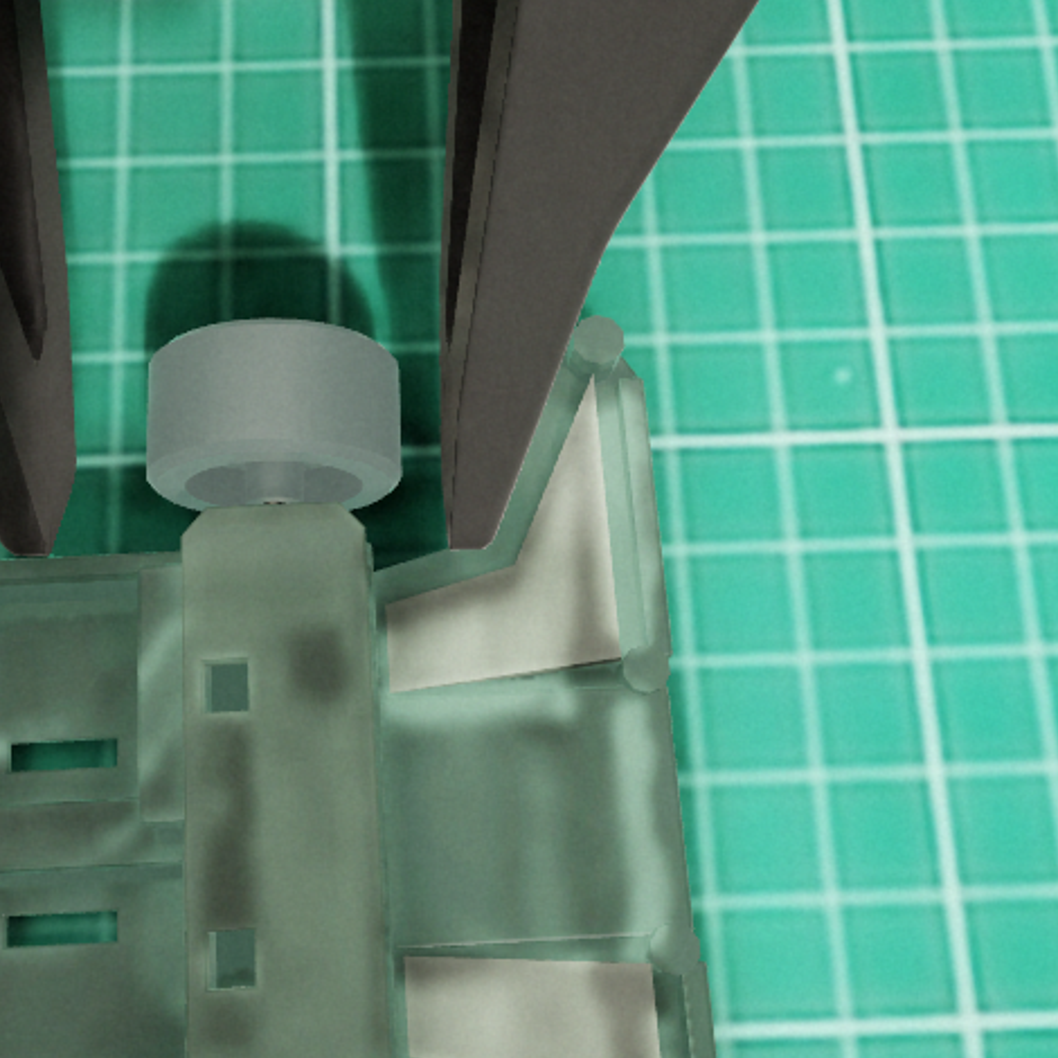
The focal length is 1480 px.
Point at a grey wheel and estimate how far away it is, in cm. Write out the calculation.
Location: (296, 444)
Edges: (146, 414), (400, 414)
Apparent size = 400 - 146 = 254 px
Physical size: about 2.1 cm
Distance = focal length * physical size / apparent size = 1480 * 2.1 / 254 = 12.2 cm
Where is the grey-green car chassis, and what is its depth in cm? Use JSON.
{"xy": [370, 876], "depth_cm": 10.8}
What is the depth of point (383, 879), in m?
0.111
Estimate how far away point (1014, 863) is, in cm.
12.4
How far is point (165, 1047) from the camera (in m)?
0.116
